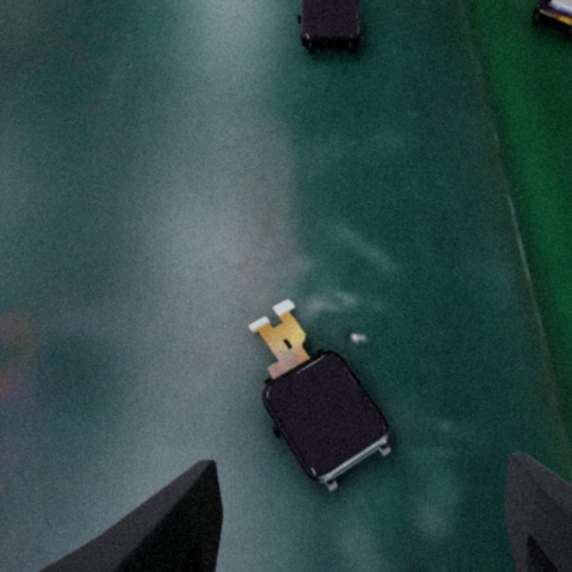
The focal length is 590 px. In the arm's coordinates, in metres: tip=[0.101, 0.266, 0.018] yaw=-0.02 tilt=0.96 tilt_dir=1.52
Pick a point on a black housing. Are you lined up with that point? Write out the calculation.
Black housing: at (381, 446)
Where the gripper would land if it went straight down: (354, 565)
Offset right in the image ~ 0.011 m
Offset up in the image ~ 0.040 m
Image right, in the arm's axes = (cos(yaw), sin(yaw)) = (cos(-0.02), sin(-0.02)) = (1.000, -0.020)
Image up, in the arm's axes = (-sin(yaw), cos(yaw)) = (0.020, 1.000)
Move = offset right * image right + offset up * image up = 0.011 * (1.000, -0.020) + 0.040 * (0.020, 1.000) = (0.012, 0.040) m
Target = tip + move = (0.101, 0.266) + (0.012, 0.040) = (0.113, 0.306) m
Distance to move = sqrt(0.012**2 + 0.040**2) = 0.042 m
Lined up (within 0.02 m)? 0.042 >= 0.02, so no
